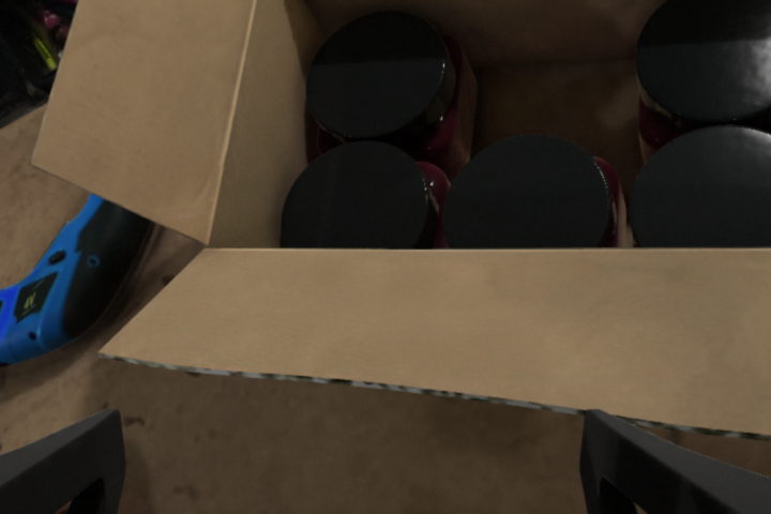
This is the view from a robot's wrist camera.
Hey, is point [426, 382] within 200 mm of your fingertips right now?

Yep.

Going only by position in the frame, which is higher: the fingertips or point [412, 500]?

The fingertips.

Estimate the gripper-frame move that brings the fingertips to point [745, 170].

Right: 182 mm, down: 33 mm, forward: 267 mm.

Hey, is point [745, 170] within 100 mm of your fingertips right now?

Nope.

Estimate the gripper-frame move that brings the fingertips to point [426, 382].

Right: 25 mm, down: 65 mm, forward: 129 mm.

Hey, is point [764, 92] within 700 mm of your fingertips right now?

Yep.

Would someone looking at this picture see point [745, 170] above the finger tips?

Yep.

